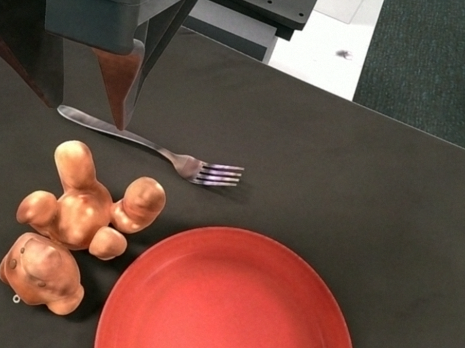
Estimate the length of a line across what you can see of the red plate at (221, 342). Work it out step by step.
Physical size: about 18.6 cm
Edges: (94, 344), (351, 344)
Apparent size = 351 - 94 = 257 px
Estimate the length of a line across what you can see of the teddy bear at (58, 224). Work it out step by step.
Physical size: about 7.1 cm
Edges: (22, 201), (111, 258)
Apparent size = sqrt((111 - 22)^2 + (258 - 201)^2) = 106 px
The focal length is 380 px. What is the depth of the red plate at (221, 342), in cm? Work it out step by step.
Depth = focal length * physical size / apparent size = 380 * 18.6 / 257 = 27.5 cm
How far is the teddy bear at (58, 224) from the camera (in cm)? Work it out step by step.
Depth = focal length * physical size / apparent size = 380 * 7.1 / 106 = 25.5 cm
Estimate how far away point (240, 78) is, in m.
0.407
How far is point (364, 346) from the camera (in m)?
0.299
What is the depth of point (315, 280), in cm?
29.7
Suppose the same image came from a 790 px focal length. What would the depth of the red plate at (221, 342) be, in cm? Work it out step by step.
Depth = focal length * physical size / apparent size = 790 * 18.6 / 257 = 57.2 cm
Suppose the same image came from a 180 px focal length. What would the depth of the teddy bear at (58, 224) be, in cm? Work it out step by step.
Depth = focal length * physical size / apparent size = 180 * 7.1 / 106 = 12.1 cm
